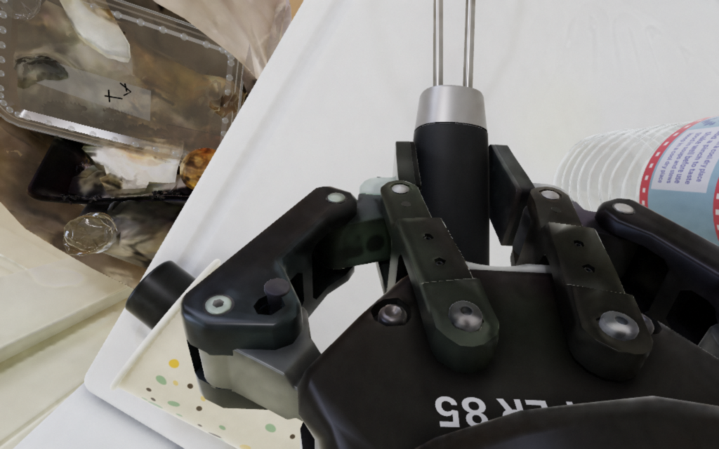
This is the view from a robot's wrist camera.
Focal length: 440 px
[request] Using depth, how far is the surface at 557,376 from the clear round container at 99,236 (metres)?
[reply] 0.447 metres.
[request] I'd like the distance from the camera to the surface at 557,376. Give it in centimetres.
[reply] 7.6 centimetres.
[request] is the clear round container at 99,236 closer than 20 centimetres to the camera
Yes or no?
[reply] No.
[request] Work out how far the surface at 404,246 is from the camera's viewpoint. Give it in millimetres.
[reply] 98 millimetres.
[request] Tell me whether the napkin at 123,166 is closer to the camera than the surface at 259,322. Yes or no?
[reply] No.
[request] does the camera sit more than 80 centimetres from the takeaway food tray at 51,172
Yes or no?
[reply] No.
